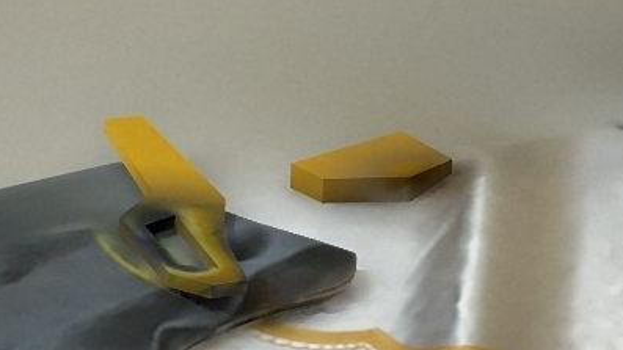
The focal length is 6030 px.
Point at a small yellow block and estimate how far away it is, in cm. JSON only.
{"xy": [402, 162], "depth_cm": 253.6}
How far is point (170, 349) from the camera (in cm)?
239.8
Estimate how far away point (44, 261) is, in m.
2.434
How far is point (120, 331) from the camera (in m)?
2.388
